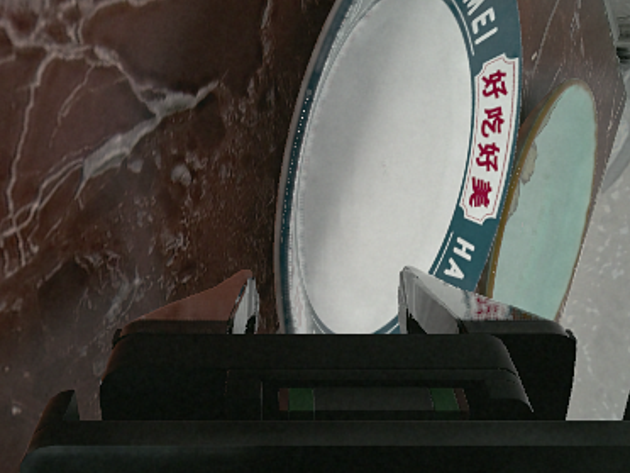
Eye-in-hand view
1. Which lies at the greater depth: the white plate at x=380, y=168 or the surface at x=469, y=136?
It would be the surface at x=469, y=136.
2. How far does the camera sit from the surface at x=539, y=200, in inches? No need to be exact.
Close to 20 inches.
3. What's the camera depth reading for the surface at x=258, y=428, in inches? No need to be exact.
About 4 inches from the camera.
